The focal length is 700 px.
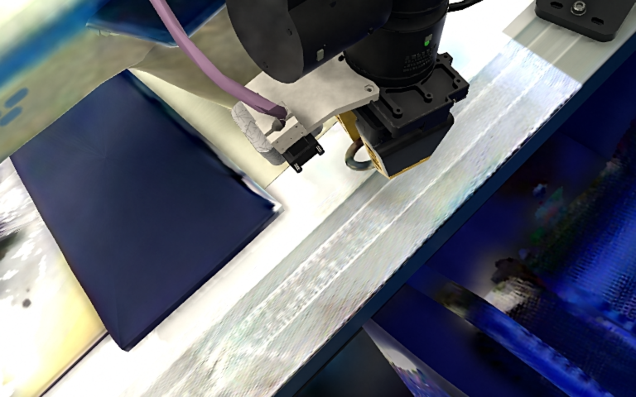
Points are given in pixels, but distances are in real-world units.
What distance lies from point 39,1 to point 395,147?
8.67 inches

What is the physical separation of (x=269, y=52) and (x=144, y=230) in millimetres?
264

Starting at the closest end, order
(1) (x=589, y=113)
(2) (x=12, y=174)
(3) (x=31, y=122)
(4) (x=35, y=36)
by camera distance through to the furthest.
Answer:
(4) (x=35, y=36) < (3) (x=31, y=122) < (2) (x=12, y=174) < (1) (x=589, y=113)

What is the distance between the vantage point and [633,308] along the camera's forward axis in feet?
2.981

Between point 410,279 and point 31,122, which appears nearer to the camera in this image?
point 31,122

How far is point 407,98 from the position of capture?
1.378 ft

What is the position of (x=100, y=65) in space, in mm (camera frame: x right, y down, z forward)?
(-132, -81, 429)

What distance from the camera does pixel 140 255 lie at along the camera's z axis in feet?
1.794

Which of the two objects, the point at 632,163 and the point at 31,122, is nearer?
the point at 31,122

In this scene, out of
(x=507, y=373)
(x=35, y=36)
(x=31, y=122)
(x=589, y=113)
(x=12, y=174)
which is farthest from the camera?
(x=589, y=113)

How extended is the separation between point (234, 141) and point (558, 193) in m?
0.583

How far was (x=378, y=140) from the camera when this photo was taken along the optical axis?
0.429m

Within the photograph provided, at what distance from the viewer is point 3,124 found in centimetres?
40.4

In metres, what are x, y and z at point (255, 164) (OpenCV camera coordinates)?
(-0.051, -0.028, 0.576)

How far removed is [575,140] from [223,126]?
632mm

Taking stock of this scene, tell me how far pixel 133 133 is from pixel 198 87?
111 mm

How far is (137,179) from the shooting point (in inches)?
22.67

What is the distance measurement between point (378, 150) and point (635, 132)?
626 millimetres

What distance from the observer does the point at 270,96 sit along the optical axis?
1.375ft

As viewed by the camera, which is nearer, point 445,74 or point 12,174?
point 445,74

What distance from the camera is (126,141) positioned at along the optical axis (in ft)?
1.947

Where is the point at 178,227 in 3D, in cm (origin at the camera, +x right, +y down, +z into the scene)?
(-10.9, 2.2, 55.1)

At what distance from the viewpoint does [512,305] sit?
933 millimetres
